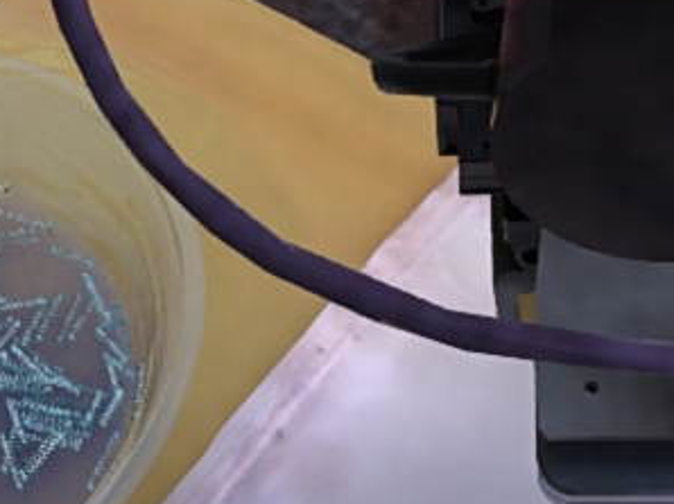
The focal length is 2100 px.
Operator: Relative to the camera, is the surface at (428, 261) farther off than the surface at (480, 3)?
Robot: Yes
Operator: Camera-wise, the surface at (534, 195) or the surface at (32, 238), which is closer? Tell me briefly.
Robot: Looks like the surface at (534, 195).
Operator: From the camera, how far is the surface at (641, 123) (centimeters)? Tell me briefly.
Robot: About 34.9 centimetres.
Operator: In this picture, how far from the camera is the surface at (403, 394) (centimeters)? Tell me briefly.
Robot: 59.0 centimetres or so.
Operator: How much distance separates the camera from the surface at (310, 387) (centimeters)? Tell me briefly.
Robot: I'd say 59.4 centimetres.
